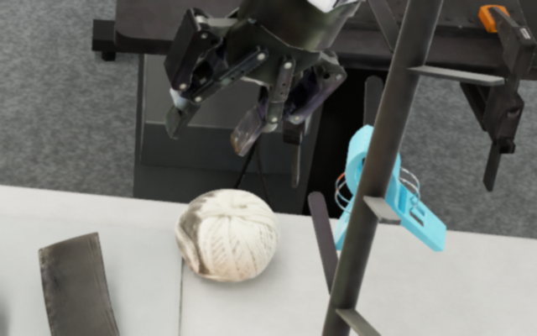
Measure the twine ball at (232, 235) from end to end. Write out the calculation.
Real size ≈ 9.4 cm
Opposite edges: (175, 235), (280, 235)
Apparent size = 280 - 175 = 105 px
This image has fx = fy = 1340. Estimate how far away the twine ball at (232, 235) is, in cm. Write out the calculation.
Depth = focal length · real size / apparent size = 1340 · 9.4 / 105 = 120.0 cm
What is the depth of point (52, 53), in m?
2.652
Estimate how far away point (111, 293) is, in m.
1.144
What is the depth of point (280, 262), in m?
1.209
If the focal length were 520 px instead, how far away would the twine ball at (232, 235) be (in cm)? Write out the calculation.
Depth = focal length · real size / apparent size = 520 · 9.4 / 105 = 46.6 cm
